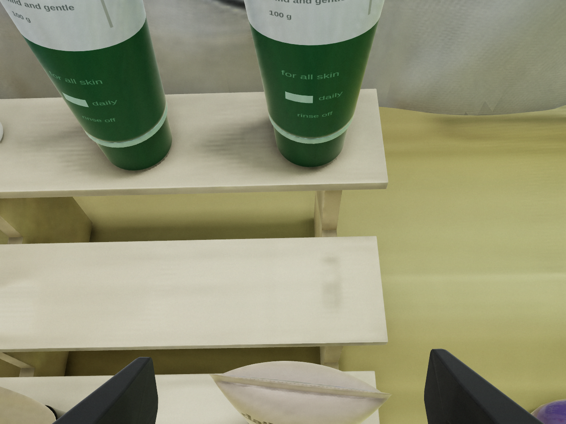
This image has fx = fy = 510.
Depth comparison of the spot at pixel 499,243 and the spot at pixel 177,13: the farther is the spot at pixel 499,243.
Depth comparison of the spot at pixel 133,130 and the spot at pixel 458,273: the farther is the spot at pixel 458,273.
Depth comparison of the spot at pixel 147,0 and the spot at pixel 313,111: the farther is the spot at pixel 147,0.
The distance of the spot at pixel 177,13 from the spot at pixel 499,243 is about 0.23 m.
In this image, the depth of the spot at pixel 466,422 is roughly 0.09 m.
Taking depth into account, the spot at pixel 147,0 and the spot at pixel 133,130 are 0.12 m apart.
